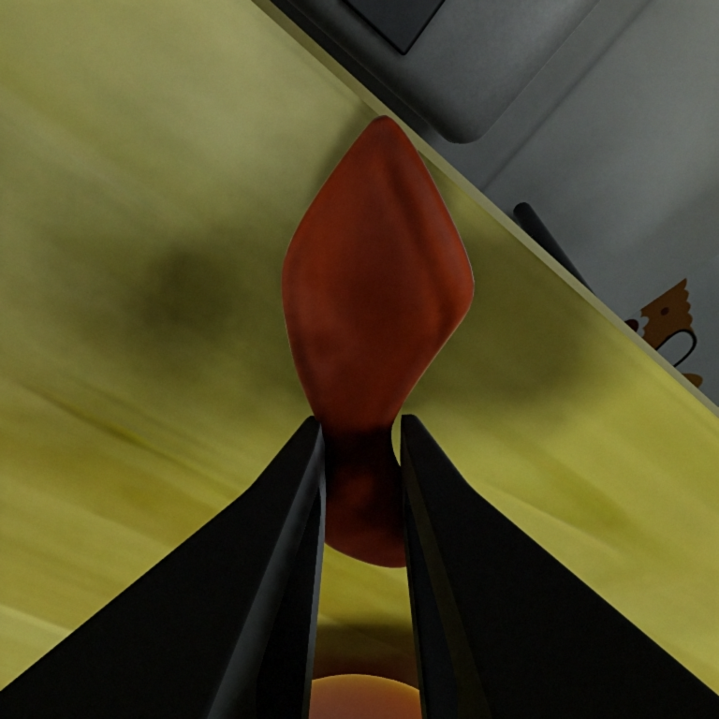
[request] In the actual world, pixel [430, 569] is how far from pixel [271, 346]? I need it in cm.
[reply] 8.9 cm
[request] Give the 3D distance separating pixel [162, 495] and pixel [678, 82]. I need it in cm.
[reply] 90.0 cm
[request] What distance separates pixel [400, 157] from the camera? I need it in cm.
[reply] 7.7 cm
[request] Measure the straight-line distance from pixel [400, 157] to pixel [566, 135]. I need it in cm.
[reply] 85.4 cm
